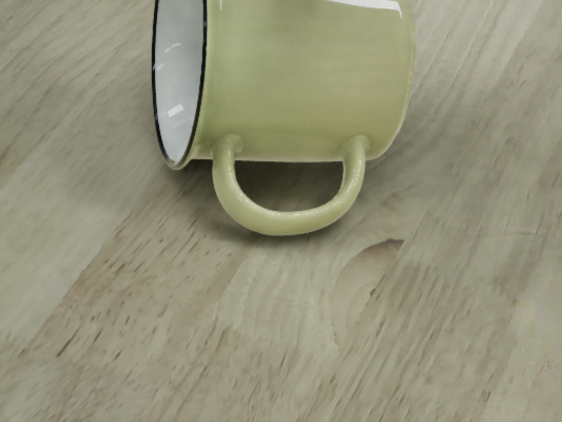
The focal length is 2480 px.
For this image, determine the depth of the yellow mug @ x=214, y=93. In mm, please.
931
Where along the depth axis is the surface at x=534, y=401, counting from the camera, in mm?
884
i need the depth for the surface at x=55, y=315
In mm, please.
898
